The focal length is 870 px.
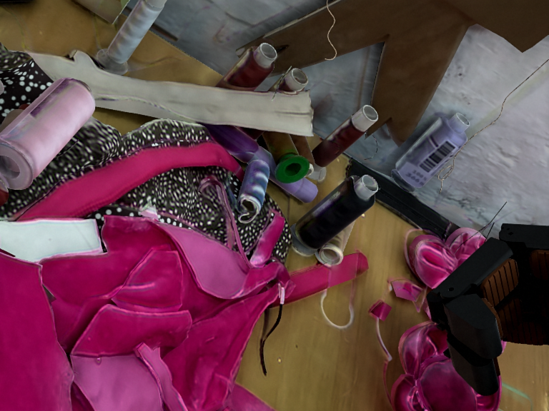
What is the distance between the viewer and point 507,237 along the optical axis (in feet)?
1.41

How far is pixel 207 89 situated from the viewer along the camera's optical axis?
1.640 feet

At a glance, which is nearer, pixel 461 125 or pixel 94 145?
pixel 94 145

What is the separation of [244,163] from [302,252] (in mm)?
65

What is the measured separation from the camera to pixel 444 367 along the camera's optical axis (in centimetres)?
49.0

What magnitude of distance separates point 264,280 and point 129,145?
0.10 metres

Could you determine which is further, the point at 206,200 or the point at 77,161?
the point at 206,200

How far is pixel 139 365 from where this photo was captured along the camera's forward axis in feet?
1.30

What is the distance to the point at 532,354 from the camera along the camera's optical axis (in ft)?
1.97

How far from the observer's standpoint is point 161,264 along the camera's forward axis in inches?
15.98

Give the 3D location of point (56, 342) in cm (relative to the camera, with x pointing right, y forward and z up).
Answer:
(-8.7, 34.9, -5.5)

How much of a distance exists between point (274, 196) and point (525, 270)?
161 mm

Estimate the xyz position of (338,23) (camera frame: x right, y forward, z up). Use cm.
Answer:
(3.9, 53.0, 11.1)

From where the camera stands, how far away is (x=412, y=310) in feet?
1.81

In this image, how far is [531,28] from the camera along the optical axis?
0.51 metres

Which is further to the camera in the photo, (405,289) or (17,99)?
(405,289)

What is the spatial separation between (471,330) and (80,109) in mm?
204
